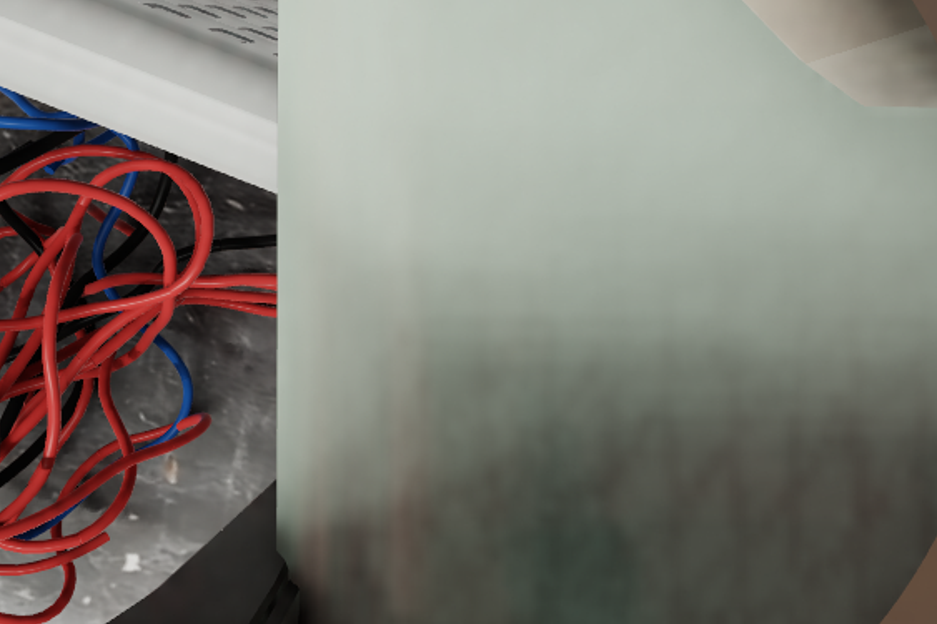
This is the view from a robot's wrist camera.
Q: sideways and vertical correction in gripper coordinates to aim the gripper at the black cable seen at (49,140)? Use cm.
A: 11.1 cm to the left / 1.3 cm down
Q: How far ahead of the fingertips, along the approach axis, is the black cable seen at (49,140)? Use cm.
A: 12.5 cm
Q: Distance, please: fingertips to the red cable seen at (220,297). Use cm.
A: 16.4 cm
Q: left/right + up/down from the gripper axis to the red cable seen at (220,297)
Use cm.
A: 8.3 cm to the left / 5.4 cm down
